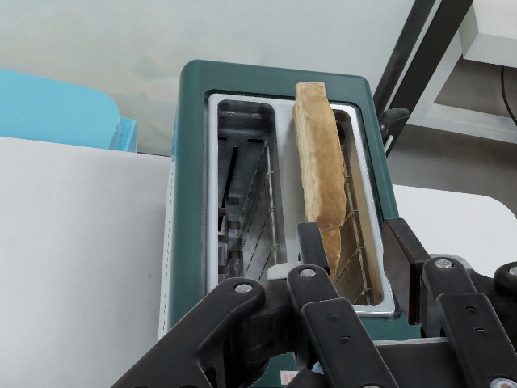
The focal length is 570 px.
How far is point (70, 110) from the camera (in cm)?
56.1
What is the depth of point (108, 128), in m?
0.556
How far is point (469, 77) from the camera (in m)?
1.518
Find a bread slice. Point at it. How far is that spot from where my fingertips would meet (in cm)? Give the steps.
Where the fingertips would meet: pixel (351, 247), depth ≈ 20.9 cm
Bread slice: pixel (328, 154), depth ≈ 26.8 cm
Ahead = object depth − fingertip depth = 26.8 − 20.9 = 5.9 cm
Right of the fingertips ≈ -0.1 cm
Down from the fingertips ≈ -3.8 cm
Total distance = √(ahead² + right² + down²) = √(5.9² + (-0.1)² + (-3.8)²) = 7.0 cm
